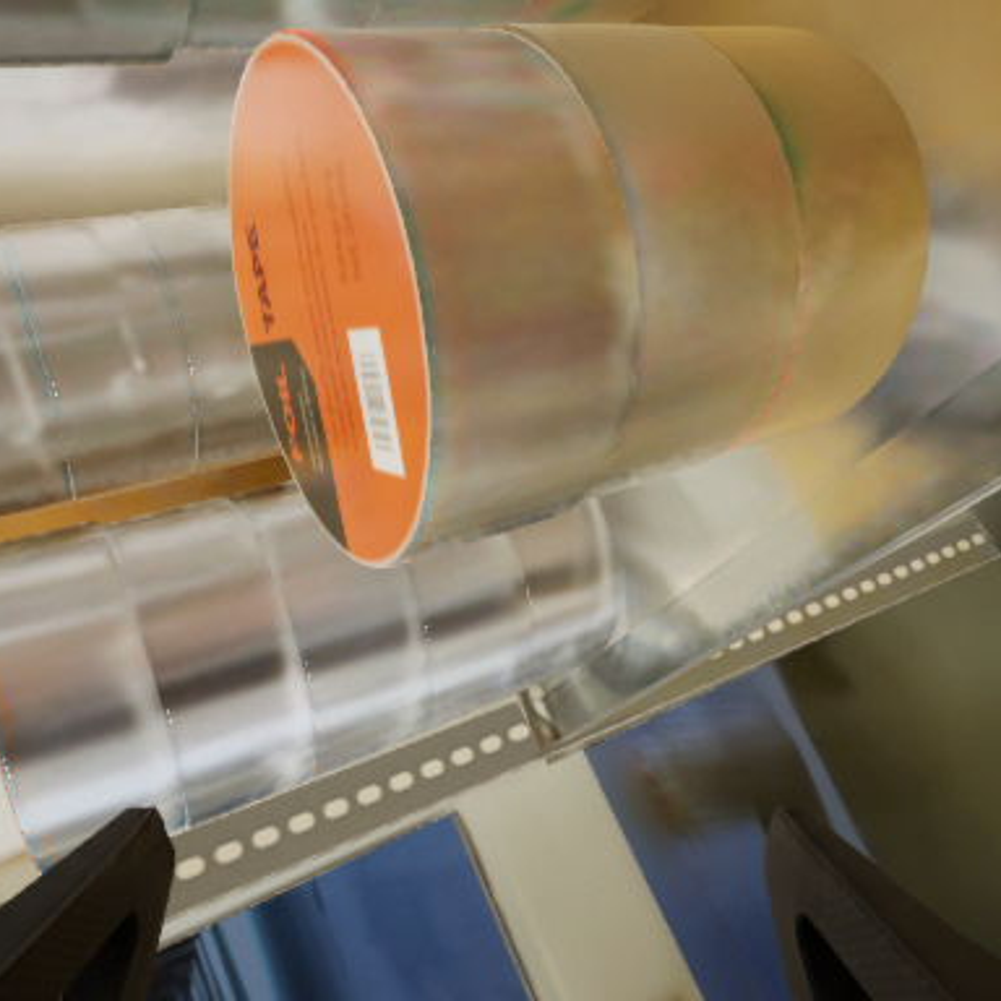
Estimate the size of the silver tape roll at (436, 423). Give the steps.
True span ≈ 11.1 cm
Opposite edges: (387, 28), (489, 536)
Apparent span = sqrt((489 - 387)^2 + (536 - 28)^2) = 518 px
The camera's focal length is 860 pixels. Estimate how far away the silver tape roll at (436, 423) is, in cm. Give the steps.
Depth = focal length * true span / apparent span = 860 * 11.1 / 518 = 18.4 cm
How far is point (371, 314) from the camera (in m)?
0.179
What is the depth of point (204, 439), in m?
0.377
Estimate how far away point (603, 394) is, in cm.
18.7
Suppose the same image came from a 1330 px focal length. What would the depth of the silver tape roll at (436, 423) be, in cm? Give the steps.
Depth = focal length * true span / apparent span = 1330 * 11.1 / 518 = 28.5 cm
